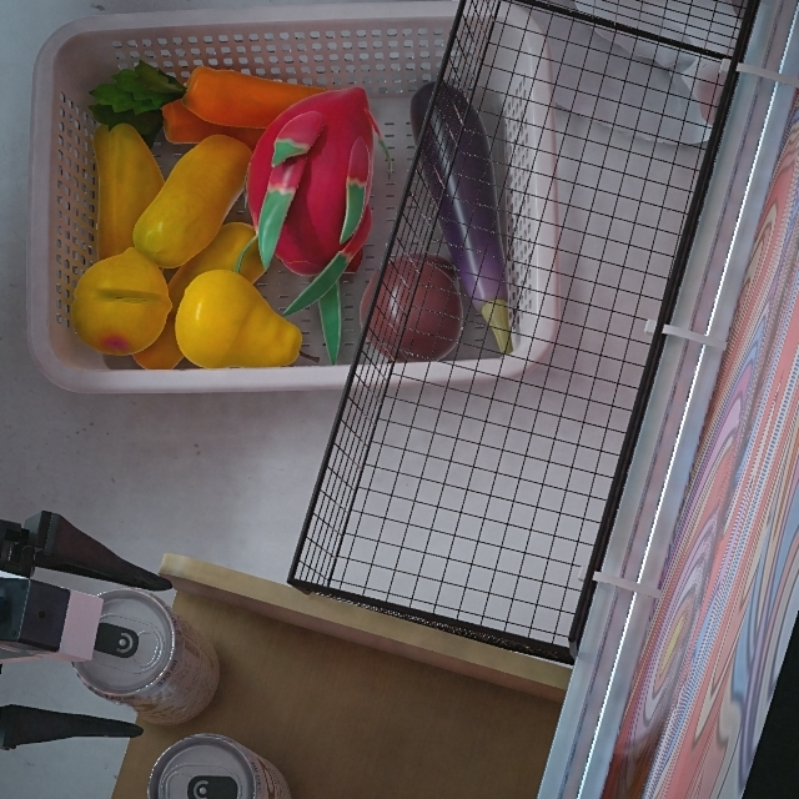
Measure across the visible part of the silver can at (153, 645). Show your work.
True size ≈ 5.7 cm
Opposite edges: (122, 707), (173, 609)
Size in the image = √((173 − 122)² + (707 − 609)²) = 110 px
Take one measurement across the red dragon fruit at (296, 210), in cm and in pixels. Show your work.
True size ≈ 9.2 cm
Opposite edges: (243, 195), (369, 232)
Size in the image = √((369 − 243)² + (232 − 195)²) = 131 px
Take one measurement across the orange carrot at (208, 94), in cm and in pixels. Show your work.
True size ≈ 3.6 cm
Opposite edges: (206, 120), (212, 68)
Size in the image = √((212 − 206)² + (120 − 68)²) = 52 px
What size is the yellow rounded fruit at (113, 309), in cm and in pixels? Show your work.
True size ≈ 6.9 cm
Opposite edges: (74, 328), (166, 284)
Size in the image = √((166 − 74)² + (328 − 284)²) = 102 px
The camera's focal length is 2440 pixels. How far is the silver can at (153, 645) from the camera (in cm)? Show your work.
Distance from the camera = focal length × true size ÷ size in the image = 2440 × 5.7 ÷ 110 = 126.4 cm
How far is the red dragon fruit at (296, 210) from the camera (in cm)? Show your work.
Distance from the camera = focal length × true size ÷ size in the image = 2440 × 9.2 ÷ 131 = 171.4 cm
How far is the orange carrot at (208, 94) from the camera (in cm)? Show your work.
Distance from the camera = focal length × true size ÷ size in the image = 2440 × 3.6 ÷ 52 = 168.9 cm
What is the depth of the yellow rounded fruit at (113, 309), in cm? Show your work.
Distance from the camera = focal length × true size ÷ size in the image = 2440 × 6.9 ÷ 102 = 165.1 cm
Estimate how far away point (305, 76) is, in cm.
170.9
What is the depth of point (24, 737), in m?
1.200
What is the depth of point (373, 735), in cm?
132.6
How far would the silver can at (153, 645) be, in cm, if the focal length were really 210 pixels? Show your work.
Distance from the camera = focal length × true size ÷ size in the image = 210 × 5.7 ÷ 110 = 10.9 cm
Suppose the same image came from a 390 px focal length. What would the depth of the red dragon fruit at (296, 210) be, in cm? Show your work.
Distance from the camera = focal length × true size ÷ size in the image = 390 × 9.2 ÷ 131 = 27.4 cm
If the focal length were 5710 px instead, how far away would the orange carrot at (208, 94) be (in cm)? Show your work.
Distance from the camera = focal length × true size ÷ size in the image = 5710 × 3.6 ÷ 52 = 395.3 cm
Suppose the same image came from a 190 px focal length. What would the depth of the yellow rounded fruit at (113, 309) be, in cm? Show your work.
Distance from the camera = focal length × true size ÷ size in the image = 190 × 6.9 ÷ 102 = 12.9 cm
